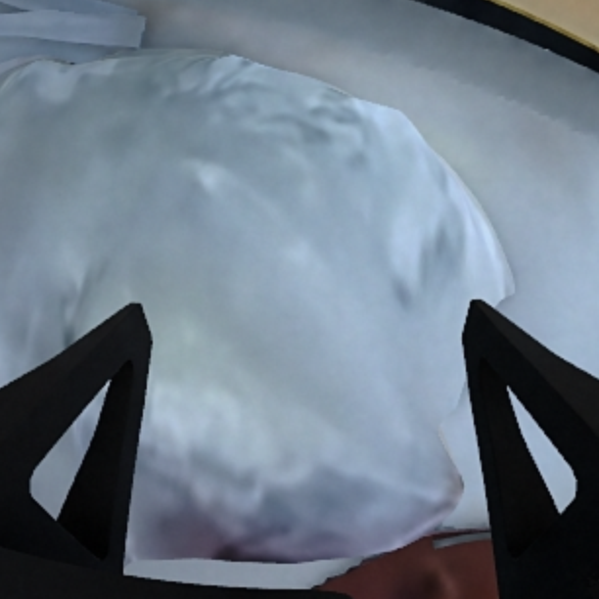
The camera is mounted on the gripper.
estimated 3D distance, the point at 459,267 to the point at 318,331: 4 inches.
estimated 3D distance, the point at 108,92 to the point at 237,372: 7 inches.
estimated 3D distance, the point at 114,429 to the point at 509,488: 4 inches.
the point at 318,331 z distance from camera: 9 inches.
